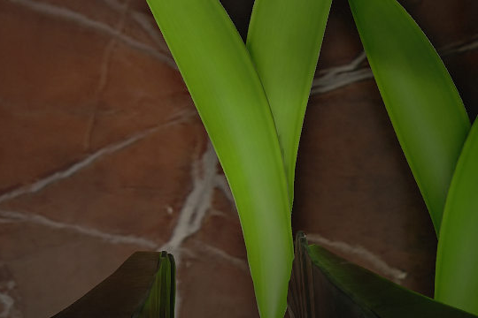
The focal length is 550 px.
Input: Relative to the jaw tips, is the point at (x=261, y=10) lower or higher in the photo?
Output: Higher
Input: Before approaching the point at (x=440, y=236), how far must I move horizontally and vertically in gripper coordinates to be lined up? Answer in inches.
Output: 2.2 in right; 0.6 in down
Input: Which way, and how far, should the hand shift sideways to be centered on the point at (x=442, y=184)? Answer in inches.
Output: 2.2 in right
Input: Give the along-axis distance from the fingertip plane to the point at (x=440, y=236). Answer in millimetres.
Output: ~42 mm
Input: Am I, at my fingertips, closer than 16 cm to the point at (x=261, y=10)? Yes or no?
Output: Yes
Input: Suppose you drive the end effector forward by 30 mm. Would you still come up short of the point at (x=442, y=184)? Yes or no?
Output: Yes
